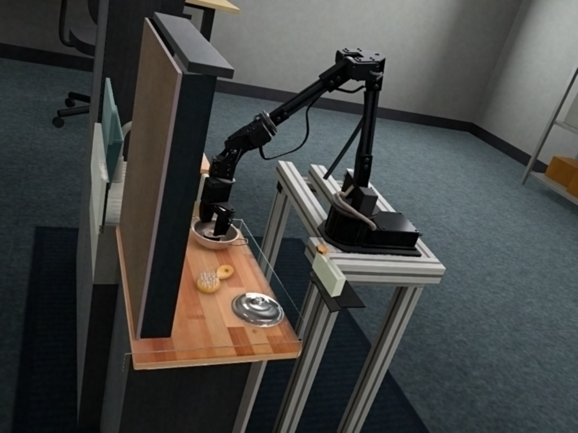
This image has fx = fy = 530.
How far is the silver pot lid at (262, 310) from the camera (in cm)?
90.3
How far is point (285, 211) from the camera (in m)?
1.47
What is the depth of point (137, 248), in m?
0.81
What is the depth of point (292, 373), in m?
1.27
